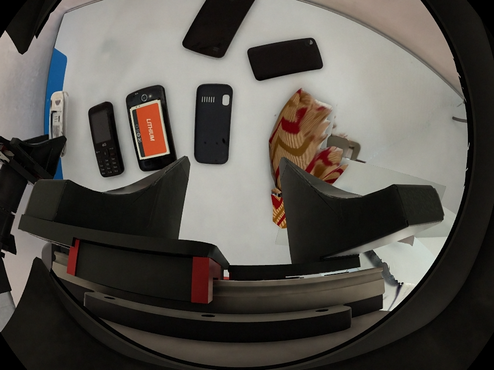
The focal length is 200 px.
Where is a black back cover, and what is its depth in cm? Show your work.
Position in the image: (212, 132)
Endpoints: (194, 122), (230, 124)
Span in pixels = sqrt((230 - 194)^2 + (124 - 122)^2) = 36 px
Actual span ≈ 5.3 cm
Depth = focal length * actual span / span in pixels = 200 * 5.3 / 36 = 29.4 cm
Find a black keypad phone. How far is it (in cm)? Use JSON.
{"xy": [107, 152], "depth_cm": 27.3}
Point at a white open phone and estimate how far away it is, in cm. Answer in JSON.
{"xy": [61, 99], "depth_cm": 20.9}
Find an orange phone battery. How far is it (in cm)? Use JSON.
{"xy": [149, 143], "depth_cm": 27.6}
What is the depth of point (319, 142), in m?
0.263
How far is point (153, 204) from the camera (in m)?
0.089
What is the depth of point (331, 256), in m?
0.071
